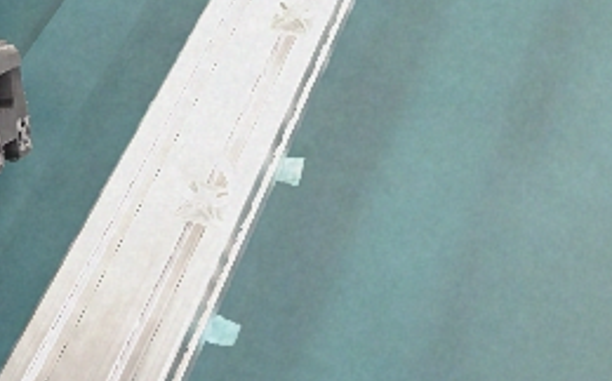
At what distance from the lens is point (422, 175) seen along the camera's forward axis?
57.1cm

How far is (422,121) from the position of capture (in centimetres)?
59.4

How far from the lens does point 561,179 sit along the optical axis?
0.569m

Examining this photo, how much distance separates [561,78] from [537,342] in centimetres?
15.7

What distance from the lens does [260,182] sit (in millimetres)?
537

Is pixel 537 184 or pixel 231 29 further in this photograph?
pixel 231 29

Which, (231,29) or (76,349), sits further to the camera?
(231,29)

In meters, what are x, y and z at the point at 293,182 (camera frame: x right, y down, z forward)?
(-0.006, -0.004, 0.568)

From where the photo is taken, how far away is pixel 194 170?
532 mm

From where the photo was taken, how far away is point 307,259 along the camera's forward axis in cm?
53.8

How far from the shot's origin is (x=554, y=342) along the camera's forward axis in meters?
0.511

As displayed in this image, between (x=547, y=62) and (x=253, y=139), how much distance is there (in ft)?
0.544

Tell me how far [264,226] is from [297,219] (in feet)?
0.049

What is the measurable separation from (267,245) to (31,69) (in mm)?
163

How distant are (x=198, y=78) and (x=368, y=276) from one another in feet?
0.414

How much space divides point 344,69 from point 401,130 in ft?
0.161

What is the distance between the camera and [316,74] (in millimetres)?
600

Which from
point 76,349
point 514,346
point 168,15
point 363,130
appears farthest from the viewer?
point 168,15

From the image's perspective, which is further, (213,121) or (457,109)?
(457,109)

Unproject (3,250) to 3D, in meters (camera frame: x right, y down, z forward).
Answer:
(-0.130, 0.026, 0.541)

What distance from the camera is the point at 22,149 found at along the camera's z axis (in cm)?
41.3

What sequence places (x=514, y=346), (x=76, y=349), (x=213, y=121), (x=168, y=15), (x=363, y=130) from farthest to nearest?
1. (x=168, y=15)
2. (x=363, y=130)
3. (x=213, y=121)
4. (x=514, y=346)
5. (x=76, y=349)

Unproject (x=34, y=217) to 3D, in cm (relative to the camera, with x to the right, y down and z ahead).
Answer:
(-12.0, 1.2, 55.4)
